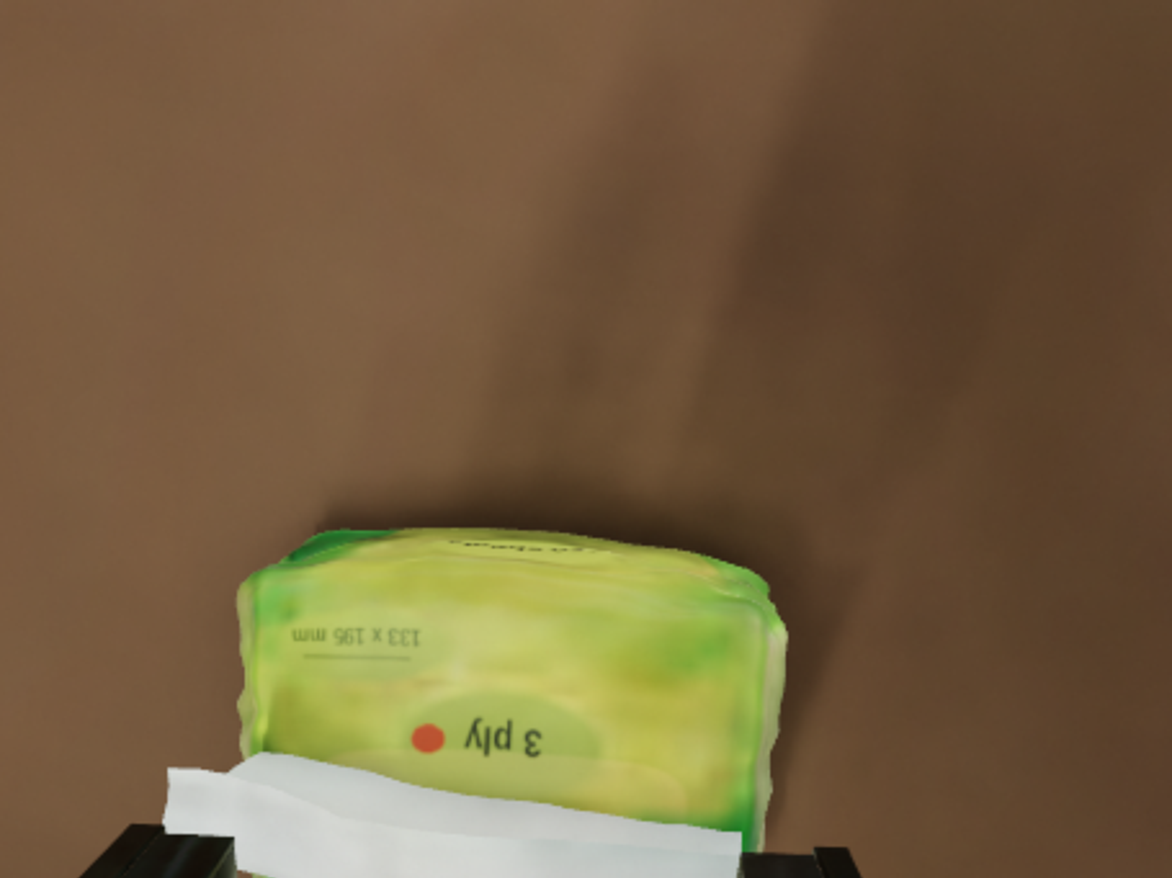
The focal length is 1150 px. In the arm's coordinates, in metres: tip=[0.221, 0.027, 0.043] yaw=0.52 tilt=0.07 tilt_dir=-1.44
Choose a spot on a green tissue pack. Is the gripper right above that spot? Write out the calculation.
Green tissue pack: pixel (480, 624)
Spot straight below the gripper: (557, 641)
Error right in the picture ≈ -0.019 m
Error up in the picture ≈ 0.004 m
Picture right, in the arm's axes = (cos(yaw), sin(yaw)) = (cos(0.52), sin(0.52)) = (0.868, 0.497)
Picture up, in the arm's axes = (-sin(yaw), cos(yaw)) = (-0.497, 0.868)
Move = error right * picture right + error up * picture up = -0.019 * (0.868, 0.497) + 0.004 * (-0.497, 0.868) = (-0.018, -0.006) m
Goal = tip + move = (0.221, 0.027) + (-0.018, -0.006) = (0.203, 0.021) m
Distance to move = sqrt((-0.018)^2 + (-0.006)^2) = 0.019 m
Lined up (within 0.02 m)? 0.019 < 0.02, so yes
